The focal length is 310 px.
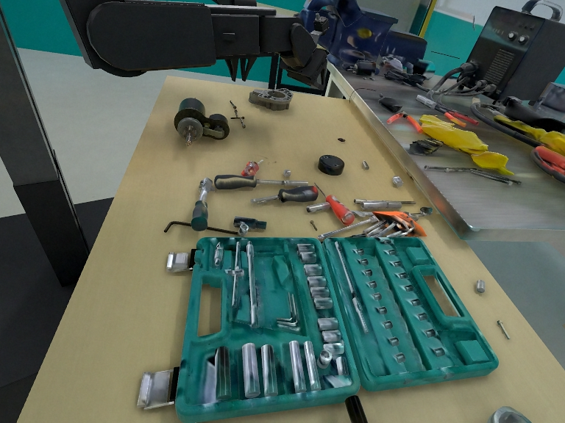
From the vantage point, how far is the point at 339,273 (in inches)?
17.72

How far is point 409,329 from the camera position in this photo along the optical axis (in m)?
0.402

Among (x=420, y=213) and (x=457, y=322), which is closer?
(x=457, y=322)

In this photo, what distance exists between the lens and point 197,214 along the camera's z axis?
0.482m

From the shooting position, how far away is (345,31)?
3.967ft

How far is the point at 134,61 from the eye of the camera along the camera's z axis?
44.4cm

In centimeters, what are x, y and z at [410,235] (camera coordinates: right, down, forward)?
(24.7, 4.7, 56.9)

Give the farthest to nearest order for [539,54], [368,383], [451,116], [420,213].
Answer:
[539,54], [451,116], [420,213], [368,383]

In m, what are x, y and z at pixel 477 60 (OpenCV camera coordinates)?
(0.841, -0.647, 1.250)

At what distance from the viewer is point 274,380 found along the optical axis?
1.047 feet

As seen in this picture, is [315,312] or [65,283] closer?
[315,312]

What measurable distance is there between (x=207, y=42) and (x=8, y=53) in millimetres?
365

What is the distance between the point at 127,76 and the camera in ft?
1.526

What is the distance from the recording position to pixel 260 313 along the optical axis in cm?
39.5

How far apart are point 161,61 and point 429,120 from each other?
80.9cm

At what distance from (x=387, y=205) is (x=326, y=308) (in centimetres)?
31.1

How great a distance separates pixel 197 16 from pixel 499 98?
4.211ft
